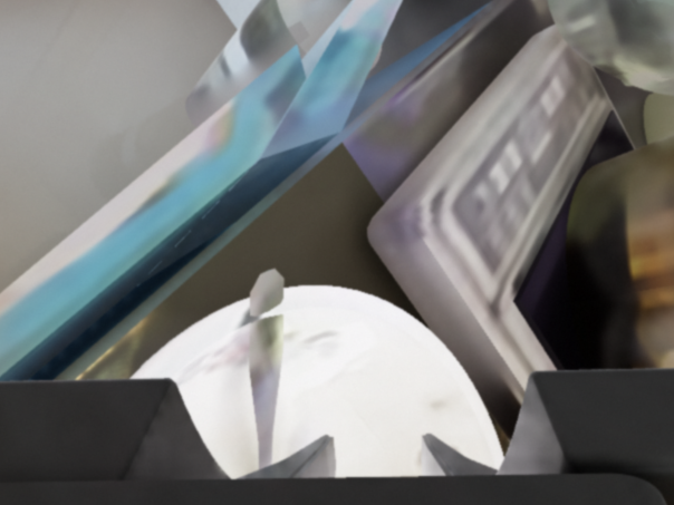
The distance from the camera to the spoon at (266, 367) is 20.8 centimetres.
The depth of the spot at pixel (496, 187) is 33.4 centimetres.
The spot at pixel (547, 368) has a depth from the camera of 33.0 centimetres.
